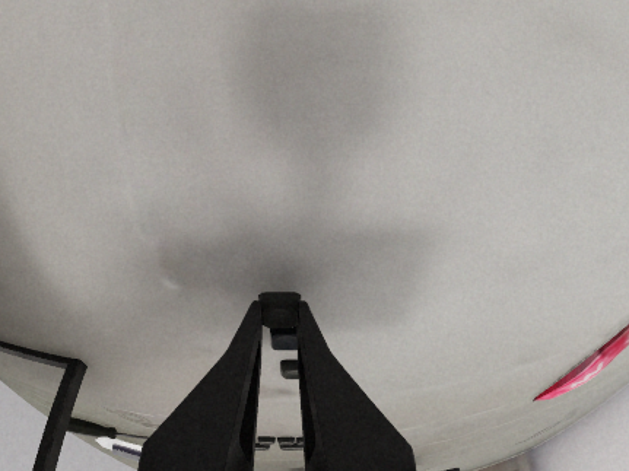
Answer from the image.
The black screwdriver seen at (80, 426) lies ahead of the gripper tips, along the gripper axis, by 0.7 centimeters.
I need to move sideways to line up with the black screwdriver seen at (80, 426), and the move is 26.0 centimeters to the left.
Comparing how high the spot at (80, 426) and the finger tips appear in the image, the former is lower.
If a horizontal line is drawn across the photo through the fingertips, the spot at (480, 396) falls below it.
